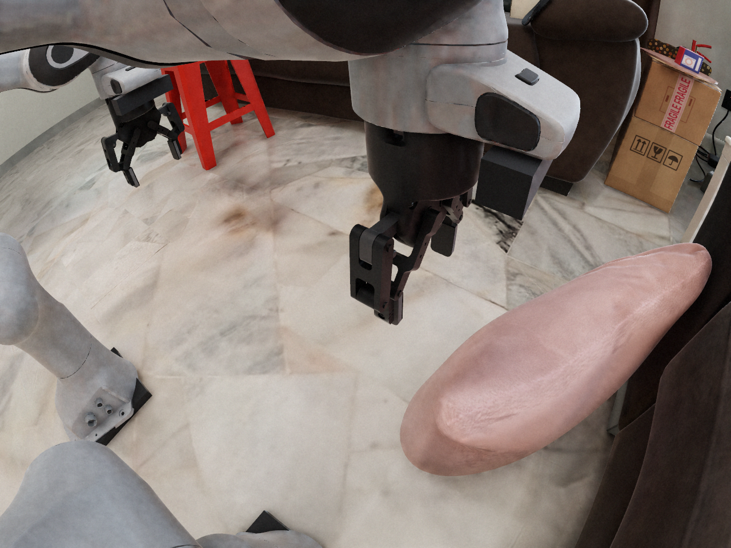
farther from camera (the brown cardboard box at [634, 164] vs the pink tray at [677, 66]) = brown cardboard box
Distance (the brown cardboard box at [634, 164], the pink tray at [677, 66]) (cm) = 34.6
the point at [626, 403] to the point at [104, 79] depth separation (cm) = 6.1
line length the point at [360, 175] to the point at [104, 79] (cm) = 76.7
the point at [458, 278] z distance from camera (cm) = 74.7
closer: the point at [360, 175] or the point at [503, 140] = point at [503, 140]
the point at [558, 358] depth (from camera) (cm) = 28.5
